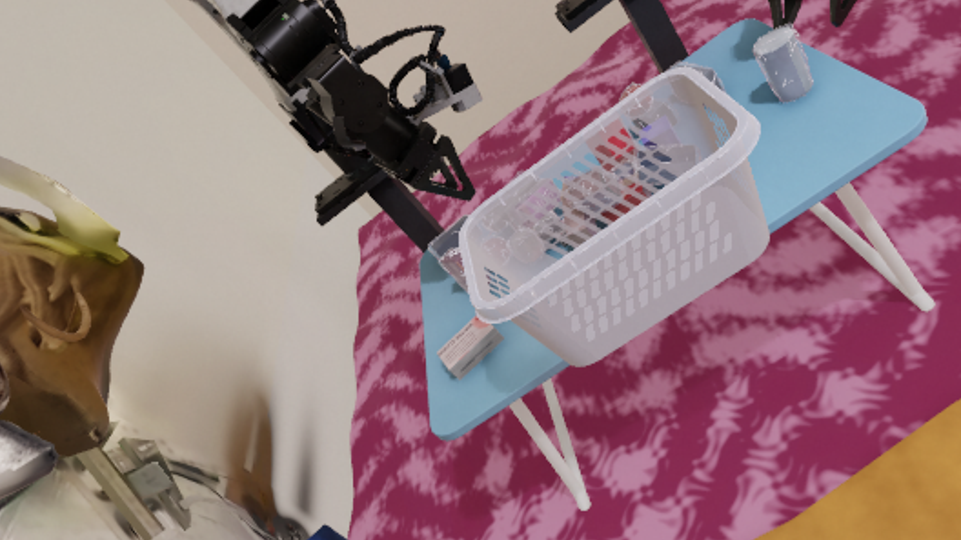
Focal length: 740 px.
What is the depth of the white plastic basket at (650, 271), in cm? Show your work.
Physical size ≈ 26.9 cm
Opposite edges: (493, 323), (760, 126)
Size in the image = sqrt((760 - 493)^2 + (323 - 126)^2) = 332 px
Distance = focal length * physical size / size in the image = 740 * 26.9 / 332 = 60.0 cm
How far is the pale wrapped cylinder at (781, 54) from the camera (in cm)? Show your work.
Physical size ≈ 7.6 cm
Opposite edges: (770, 31), (802, 96)
Size in the image = sqrt((802 - 770)^2 + (96 - 31)^2) = 72 px
Distance = focal length * physical size / size in the image = 740 * 7.6 / 72 = 78.1 cm
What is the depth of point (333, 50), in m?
0.742
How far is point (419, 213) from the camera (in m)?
1.156
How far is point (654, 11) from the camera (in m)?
1.030
